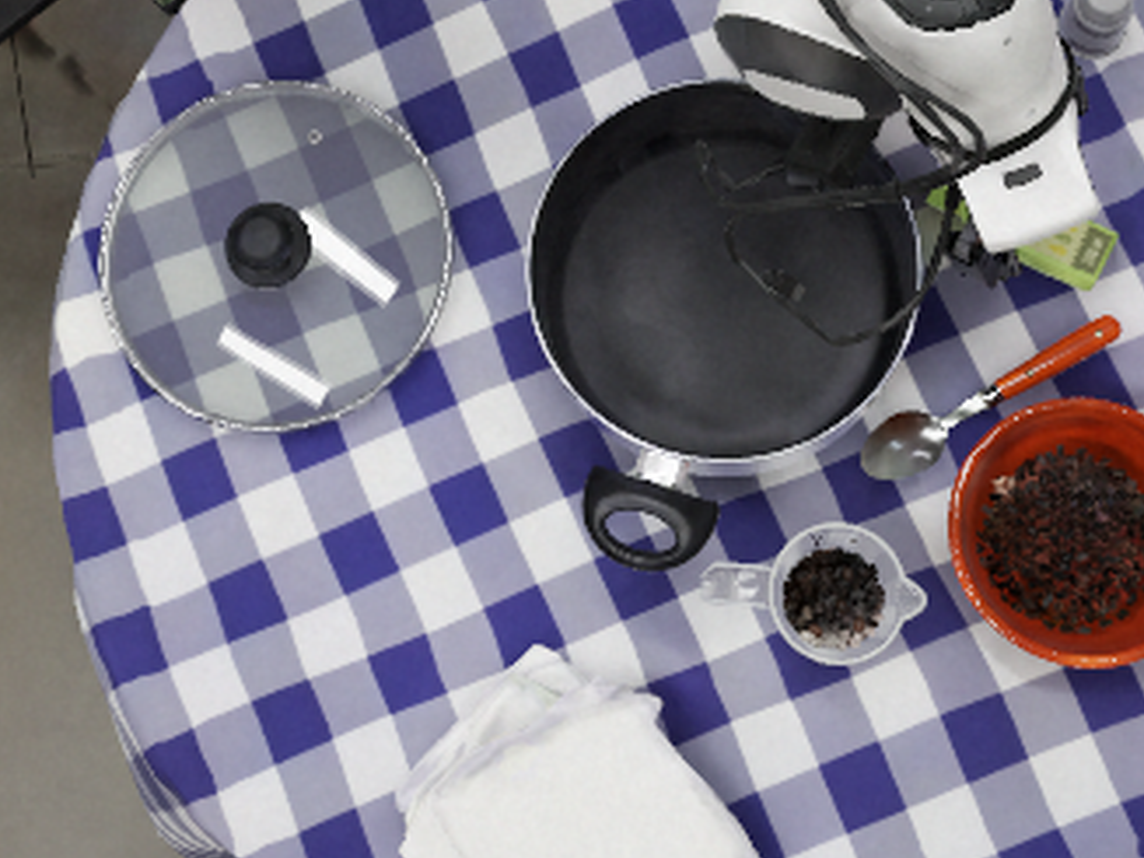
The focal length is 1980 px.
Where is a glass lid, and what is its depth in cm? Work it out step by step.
Position in the image: (295, 229)
Endpoints: (148, 384), (403, 129)
Apparent span = √((403 − 148)² + (384 − 129)²) = 361 px
Actual span ≈ 24.8 cm
Depth = focal length × actual span / apparent span = 1980 × 24.8 / 361 = 136.0 cm
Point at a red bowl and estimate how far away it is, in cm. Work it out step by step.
Position in the image: (1138, 635)
Endpoints: (1086, 399), (1086, 668)
Apparent span = 668 − 399 = 269 px
Actual span ≈ 16.4 cm
Depth = focal length × actual span / apparent span = 1980 × 16.4 / 269 = 120.7 cm
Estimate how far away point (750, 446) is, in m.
1.308
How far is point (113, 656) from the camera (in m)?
1.324
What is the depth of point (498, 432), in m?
1.333
